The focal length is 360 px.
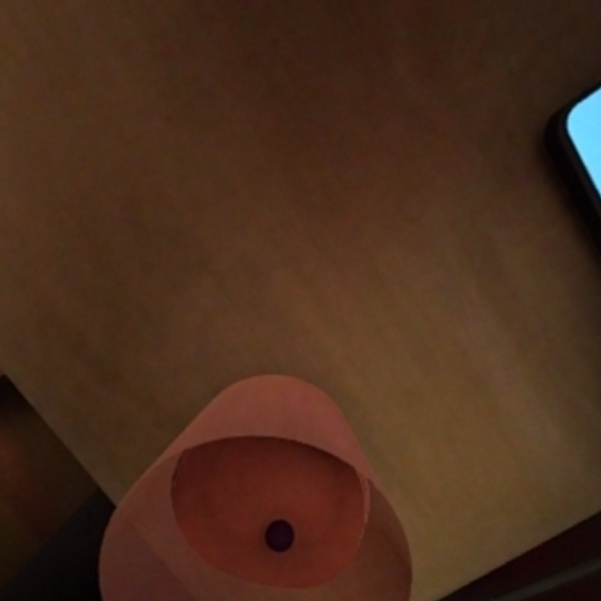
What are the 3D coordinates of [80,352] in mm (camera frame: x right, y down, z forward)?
(-80, 22, 131)

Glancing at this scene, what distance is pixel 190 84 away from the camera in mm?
130

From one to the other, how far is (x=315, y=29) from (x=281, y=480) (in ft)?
0.469

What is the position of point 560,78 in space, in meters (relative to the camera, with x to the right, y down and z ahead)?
(0.085, -0.069, 0.131)

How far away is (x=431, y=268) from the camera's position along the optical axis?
132 millimetres

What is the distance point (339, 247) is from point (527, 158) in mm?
69

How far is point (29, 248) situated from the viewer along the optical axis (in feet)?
0.426

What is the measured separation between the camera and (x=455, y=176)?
13.2 cm

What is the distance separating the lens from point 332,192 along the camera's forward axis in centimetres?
13.1

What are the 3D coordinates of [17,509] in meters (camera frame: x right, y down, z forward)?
(-0.353, 0.267, 0.416)

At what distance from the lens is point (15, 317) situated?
0.130 meters

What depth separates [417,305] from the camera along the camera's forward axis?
0.434 ft

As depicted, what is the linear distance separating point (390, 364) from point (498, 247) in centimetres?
5.6

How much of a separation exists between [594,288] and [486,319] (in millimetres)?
40

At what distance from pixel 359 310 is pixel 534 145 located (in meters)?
0.080

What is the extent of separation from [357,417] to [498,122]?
112mm

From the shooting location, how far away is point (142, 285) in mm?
131

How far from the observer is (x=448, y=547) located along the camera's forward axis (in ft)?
0.441
